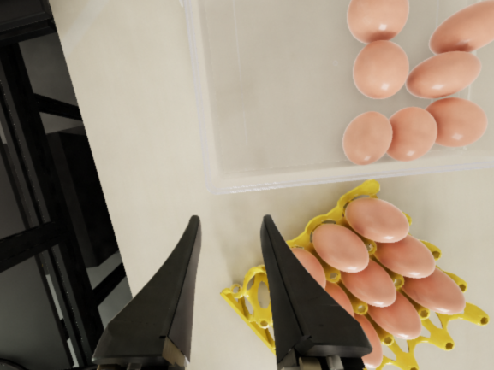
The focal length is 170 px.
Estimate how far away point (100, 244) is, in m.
0.51
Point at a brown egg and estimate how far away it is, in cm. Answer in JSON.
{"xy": [375, 139], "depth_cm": 17.2}
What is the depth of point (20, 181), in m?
0.26
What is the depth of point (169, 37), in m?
0.21
